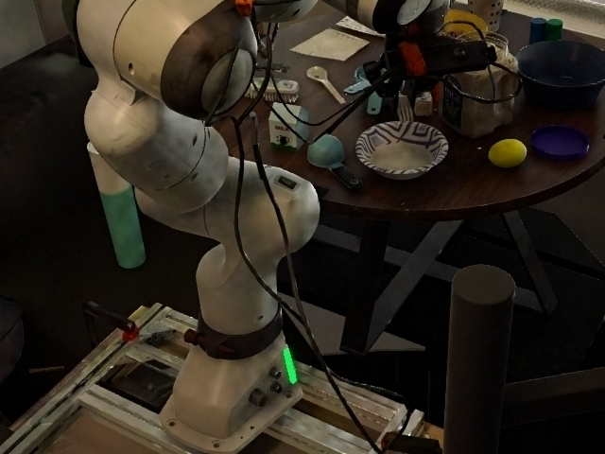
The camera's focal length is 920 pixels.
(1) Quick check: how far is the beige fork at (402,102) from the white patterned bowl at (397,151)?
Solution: About 0.3 feet apart.
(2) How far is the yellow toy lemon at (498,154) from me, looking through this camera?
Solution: 4.7 feet.
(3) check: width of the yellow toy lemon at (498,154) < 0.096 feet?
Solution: No.
